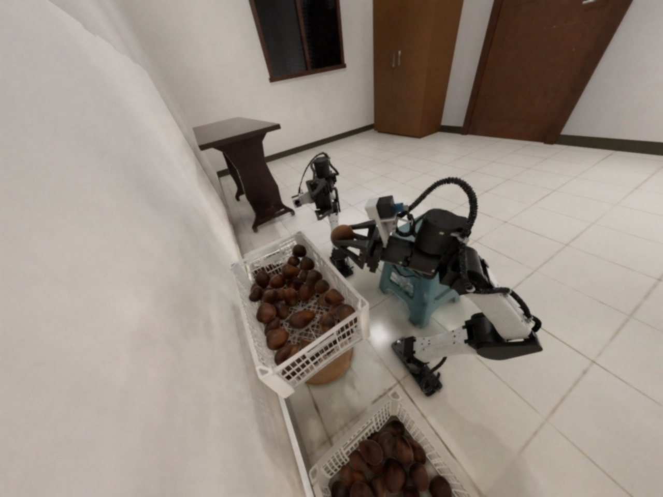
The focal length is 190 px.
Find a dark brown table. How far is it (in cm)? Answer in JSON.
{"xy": [241, 163], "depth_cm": 132.8}
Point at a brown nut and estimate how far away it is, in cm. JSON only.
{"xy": [277, 338], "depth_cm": 51.5}
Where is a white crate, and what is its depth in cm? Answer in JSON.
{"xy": [390, 400], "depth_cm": 57.5}
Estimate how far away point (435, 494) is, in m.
0.489
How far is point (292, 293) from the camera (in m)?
0.633
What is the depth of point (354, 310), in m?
0.524
